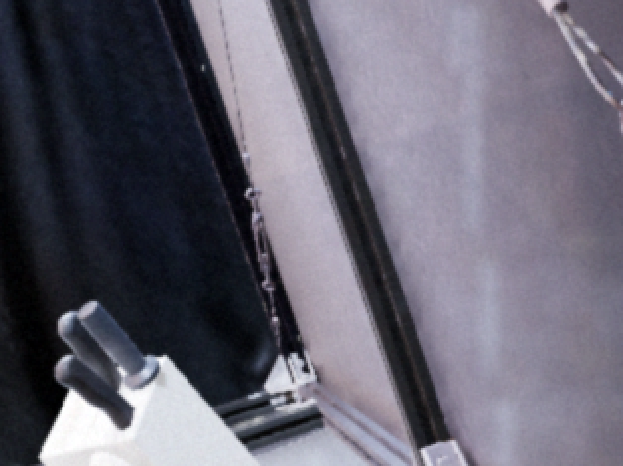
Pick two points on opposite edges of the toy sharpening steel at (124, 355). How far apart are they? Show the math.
Real span: about 5.7 cm
Endpoints: (79, 310), (150, 381)
Span in the image = sqrt((150 - 79)^2 + (381 - 310)^2) = 100 px
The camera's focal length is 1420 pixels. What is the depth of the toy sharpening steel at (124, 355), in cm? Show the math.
Depth = focal length * real span / span in the image = 1420 * 5.7 / 100 = 80.9 cm
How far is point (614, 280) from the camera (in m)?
0.444
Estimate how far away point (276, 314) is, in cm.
136.6
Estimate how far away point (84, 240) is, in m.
1.381
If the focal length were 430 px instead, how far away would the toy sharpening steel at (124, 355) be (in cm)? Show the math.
Depth = focal length * real span / span in the image = 430 * 5.7 / 100 = 24.5 cm
